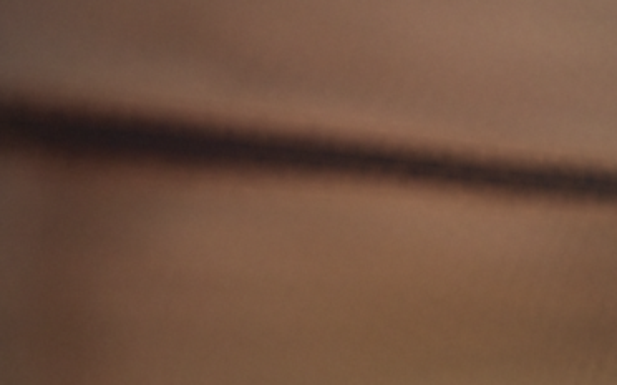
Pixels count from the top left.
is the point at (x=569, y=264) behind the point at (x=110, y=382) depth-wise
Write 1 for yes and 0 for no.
1
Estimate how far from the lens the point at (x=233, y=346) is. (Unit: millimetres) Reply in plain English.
The point at (x=233, y=346) is at a depth of 73 mm.
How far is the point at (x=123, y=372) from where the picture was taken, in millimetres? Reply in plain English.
From where the picture was taken, the point at (x=123, y=372) is about 69 mm away.
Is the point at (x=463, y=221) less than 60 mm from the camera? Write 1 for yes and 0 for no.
0
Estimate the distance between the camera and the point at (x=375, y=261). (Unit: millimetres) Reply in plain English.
From the viewpoint of this photo, the point at (x=375, y=261) is 79 mm away.
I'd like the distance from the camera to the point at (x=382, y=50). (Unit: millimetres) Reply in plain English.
Looking through the camera, the point at (x=382, y=50) is about 81 mm away.
